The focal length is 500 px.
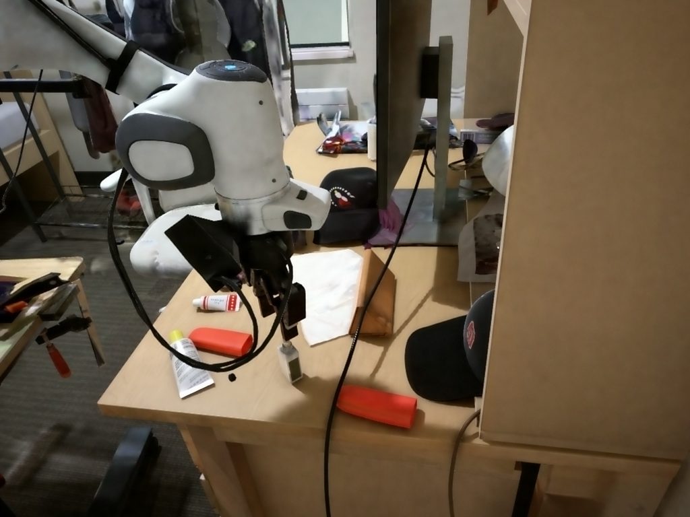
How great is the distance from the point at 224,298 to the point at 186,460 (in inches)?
34.33

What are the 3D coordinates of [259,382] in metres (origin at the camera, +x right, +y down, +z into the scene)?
(-0.130, 0.190, 0.756)

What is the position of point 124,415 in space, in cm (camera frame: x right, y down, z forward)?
(-33.5, 23.8, 75.1)

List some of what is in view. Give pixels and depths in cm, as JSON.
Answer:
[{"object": "small white bottle", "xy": [295, 372], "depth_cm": 74.3}]

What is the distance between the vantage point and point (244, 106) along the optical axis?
19.33 inches

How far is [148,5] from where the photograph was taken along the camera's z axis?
1.553m

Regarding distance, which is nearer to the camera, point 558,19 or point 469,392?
point 558,19

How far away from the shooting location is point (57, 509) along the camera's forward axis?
1431 millimetres

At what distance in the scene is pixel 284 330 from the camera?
665 mm

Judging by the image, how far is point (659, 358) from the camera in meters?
0.521

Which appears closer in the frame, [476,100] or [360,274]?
[360,274]

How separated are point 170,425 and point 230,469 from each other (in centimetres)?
93.8

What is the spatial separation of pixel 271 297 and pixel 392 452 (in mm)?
276

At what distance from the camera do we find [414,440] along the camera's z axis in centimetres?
66.1

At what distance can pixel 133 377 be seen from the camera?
30.90 inches

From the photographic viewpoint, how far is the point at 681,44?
14.01 inches

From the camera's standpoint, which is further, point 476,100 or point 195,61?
point 195,61

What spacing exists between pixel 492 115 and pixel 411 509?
118.5 cm
